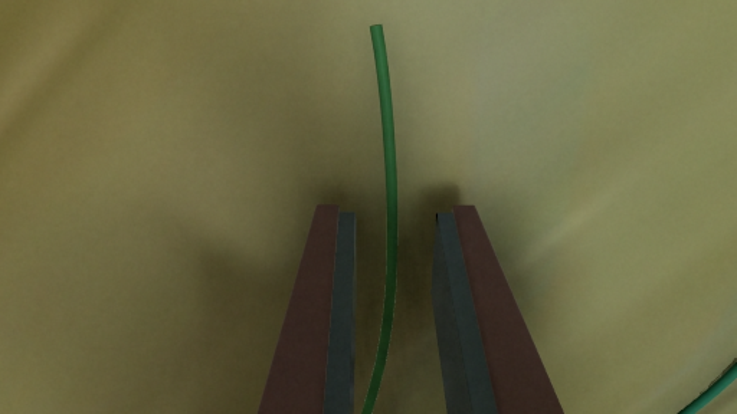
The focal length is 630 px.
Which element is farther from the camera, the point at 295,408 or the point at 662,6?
the point at 662,6

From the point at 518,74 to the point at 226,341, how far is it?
0.280 feet

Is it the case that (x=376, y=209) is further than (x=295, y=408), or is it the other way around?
(x=376, y=209)

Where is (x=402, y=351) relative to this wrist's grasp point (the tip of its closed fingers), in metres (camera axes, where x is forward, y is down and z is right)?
(0.024, 0.023, 0.003)

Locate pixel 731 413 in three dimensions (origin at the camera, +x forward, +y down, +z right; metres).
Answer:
(0.148, 0.049, 0.086)

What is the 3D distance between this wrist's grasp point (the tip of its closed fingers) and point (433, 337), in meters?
0.031

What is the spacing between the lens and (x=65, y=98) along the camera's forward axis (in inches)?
4.78

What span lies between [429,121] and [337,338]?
0.174ft

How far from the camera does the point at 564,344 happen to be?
5.57 inches

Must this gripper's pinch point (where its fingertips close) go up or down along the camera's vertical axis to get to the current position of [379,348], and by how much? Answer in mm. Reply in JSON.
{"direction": "down", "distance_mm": 20}

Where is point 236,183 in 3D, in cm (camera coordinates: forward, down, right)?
(12.8, -0.5, -2.7)

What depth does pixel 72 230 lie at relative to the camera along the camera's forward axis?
0.132 m

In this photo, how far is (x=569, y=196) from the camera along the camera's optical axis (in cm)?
12.8

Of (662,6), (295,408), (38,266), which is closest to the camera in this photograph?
(295,408)

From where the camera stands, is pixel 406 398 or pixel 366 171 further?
pixel 406 398

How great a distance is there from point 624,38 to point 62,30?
10.4 cm

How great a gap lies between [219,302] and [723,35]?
0.114 meters

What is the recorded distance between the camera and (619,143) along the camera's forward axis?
12.4cm

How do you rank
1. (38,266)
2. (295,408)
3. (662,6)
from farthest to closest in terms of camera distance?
(38,266) → (662,6) → (295,408)

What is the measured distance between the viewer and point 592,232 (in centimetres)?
13.1

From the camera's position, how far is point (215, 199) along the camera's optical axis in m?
0.129

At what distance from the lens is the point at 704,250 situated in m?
0.132

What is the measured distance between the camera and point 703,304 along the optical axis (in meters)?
0.137

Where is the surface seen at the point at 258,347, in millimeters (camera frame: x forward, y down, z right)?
(142, 32, -25)

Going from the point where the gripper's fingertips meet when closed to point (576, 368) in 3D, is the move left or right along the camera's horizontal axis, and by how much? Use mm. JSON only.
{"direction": "right", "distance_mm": 43}

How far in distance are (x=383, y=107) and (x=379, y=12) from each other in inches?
0.68
